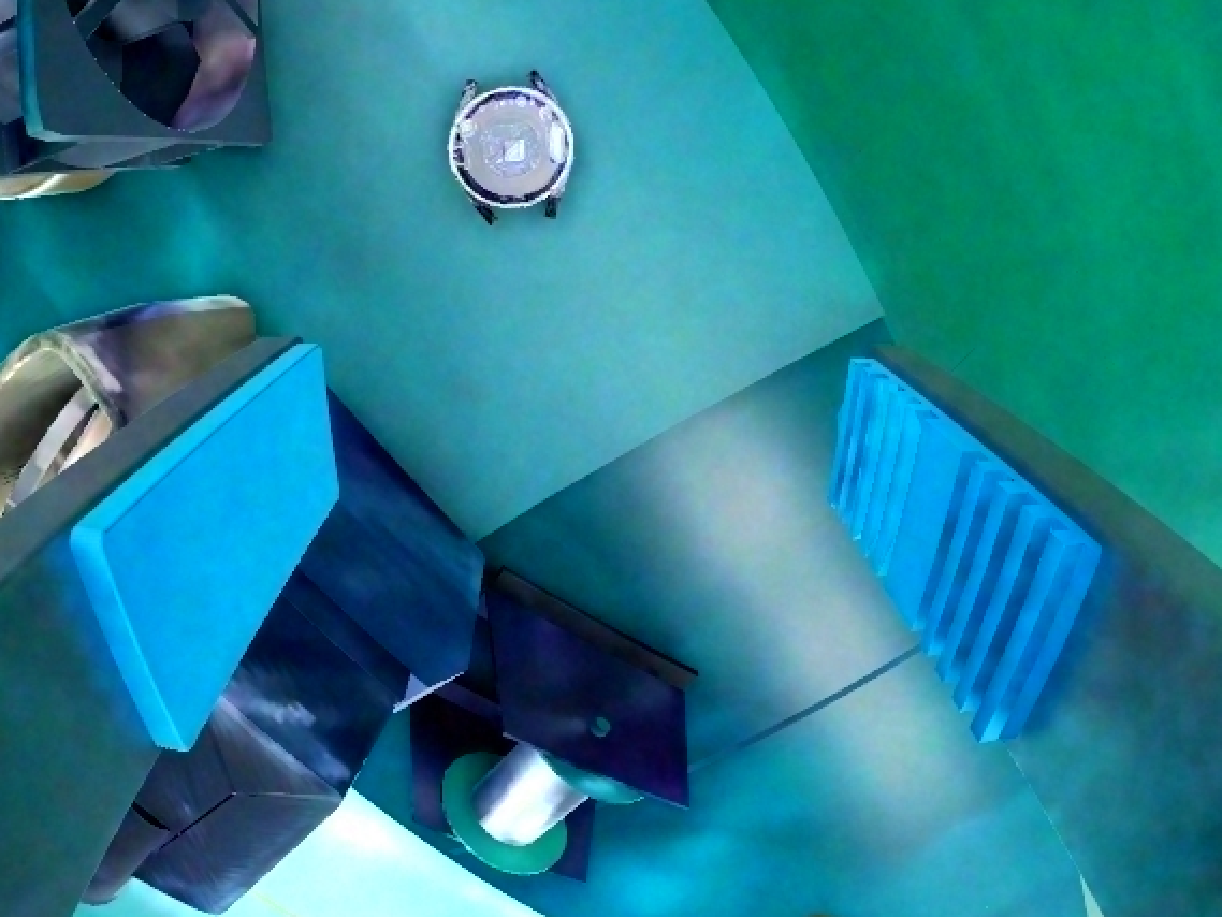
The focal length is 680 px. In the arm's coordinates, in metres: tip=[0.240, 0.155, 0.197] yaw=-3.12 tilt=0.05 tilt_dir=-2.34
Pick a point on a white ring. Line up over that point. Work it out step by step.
White ring: at (48, 447)
Where the gripper would land: (564, 263)
Offset right in the image ≈ -0.209 m
Offset up in the image ≈ -0.060 m
Image right, in the arm's axes = (cos(yaw), sin(yaw)) = (cos(-3.12), sin(-3.12)) = (-1.000, -0.022)
Image up, in the arm's axes = (-sin(yaw), cos(yaw)) = (0.022, -1.000)
Move = offset right · image right + offset up · image up = -0.209 · (-1.000, -0.022) + (-0.060) · (0.022, -1.000) = (0.208, 0.065) m
Target = tip + move = (0.240, 0.155) + (0.208, 0.065) = (0.448, 0.220) m
Distance to move = √(0.208² + 0.065²) = 0.218 m
Lined up before the move (within 0.02 m)? 0.218 ≥ 0.02, so no
